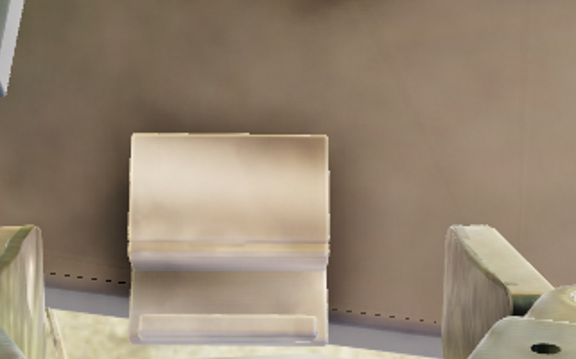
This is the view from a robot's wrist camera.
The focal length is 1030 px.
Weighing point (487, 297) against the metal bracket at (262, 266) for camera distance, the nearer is point (487, 297).
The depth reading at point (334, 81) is 255 millimeters.
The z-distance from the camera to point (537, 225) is 240 millimeters.
